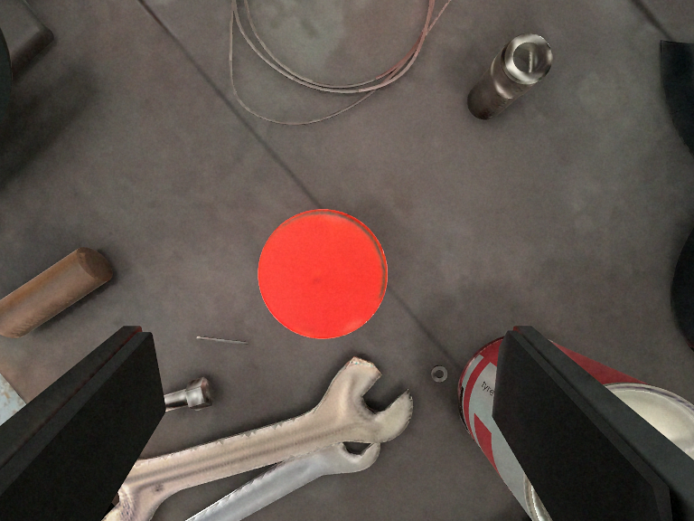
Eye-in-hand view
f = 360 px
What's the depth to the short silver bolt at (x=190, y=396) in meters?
0.187 m
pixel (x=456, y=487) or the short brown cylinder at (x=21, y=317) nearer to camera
the short brown cylinder at (x=21, y=317)
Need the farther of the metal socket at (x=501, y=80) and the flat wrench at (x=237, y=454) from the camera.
the flat wrench
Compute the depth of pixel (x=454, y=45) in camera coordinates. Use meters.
0.198 m
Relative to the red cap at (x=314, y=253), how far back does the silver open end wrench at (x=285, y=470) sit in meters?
0.051 m
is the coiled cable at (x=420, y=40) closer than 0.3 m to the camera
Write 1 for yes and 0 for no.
1
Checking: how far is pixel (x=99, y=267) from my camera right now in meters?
0.185 m
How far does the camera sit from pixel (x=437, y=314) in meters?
0.203 m
